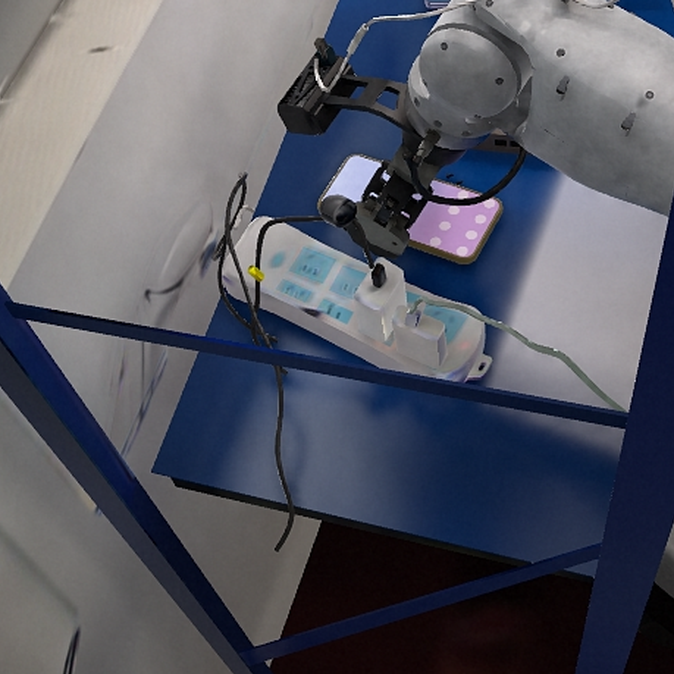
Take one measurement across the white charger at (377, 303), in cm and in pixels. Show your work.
Physical span ≈ 6.5 cm
Opposite edges: (361, 333), (398, 267)
Span in pixels = sqrt((398 - 361)^2 + (333 - 267)^2) = 76 px
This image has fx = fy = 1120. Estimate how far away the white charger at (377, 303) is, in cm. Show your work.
Depth = focal length * physical span / span in pixels = 1120 * 6.5 / 76 = 95.8 cm
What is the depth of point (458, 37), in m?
0.74
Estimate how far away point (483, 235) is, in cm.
98.7
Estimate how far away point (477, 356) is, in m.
0.92
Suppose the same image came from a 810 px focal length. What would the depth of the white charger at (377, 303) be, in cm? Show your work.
Depth = focal length * physical span / span in pixels = 810 * 6.5 / 76 = 69.3 cm
